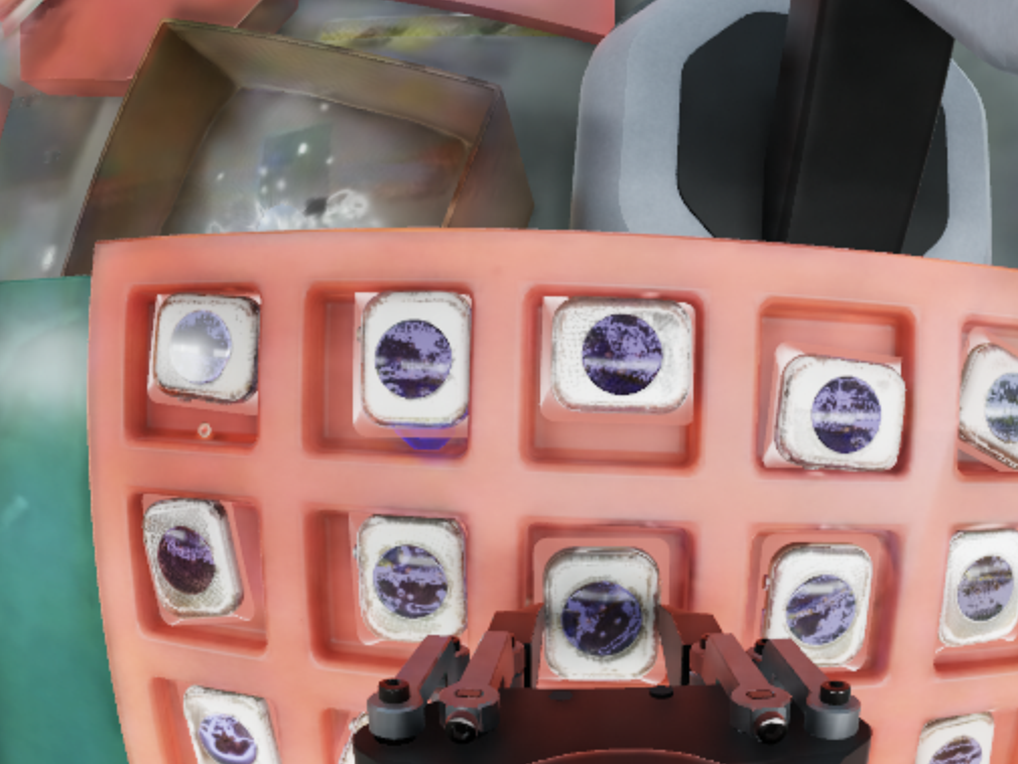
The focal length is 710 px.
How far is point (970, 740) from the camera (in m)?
0.235
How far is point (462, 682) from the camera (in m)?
0.122
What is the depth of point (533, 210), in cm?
99.2
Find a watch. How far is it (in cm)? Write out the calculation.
Position in the image: (579, 642)
Opposite edges: (601, 538), (601, 680)
Span in the image = 680 - 538 = 142 px
True span ≈ 4.8 cm
Depth = focal length · true span / span in the image = 710 · 4.8 / 142 = 24.0 cm
